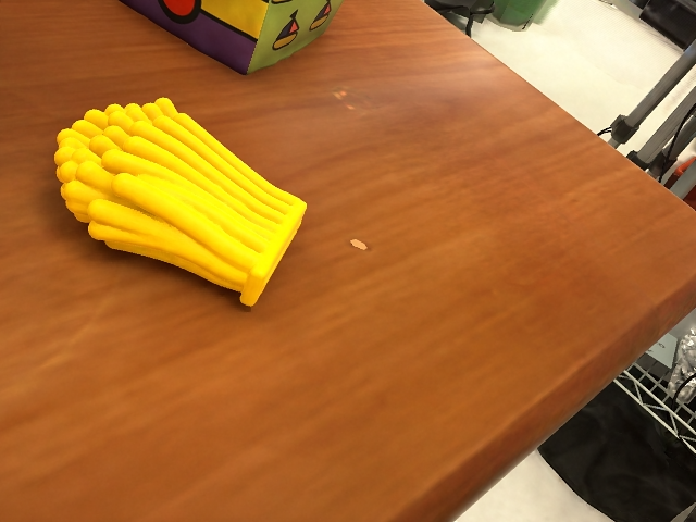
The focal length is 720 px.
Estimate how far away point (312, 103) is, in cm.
28.3
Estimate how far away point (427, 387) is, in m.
0.196
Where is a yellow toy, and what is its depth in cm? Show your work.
Position in the image: (204, 209)
Edges: (63, 129), (282, 256)
Apparent size = √((282 - 63)² + (256 - 129)²) = 253 px
Real size ≈ 6.6 cm
Distance from the camera = focal length × real size / apparent size = 720 × 6.6 / 253 = 18.8 cm
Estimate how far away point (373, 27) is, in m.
0.356
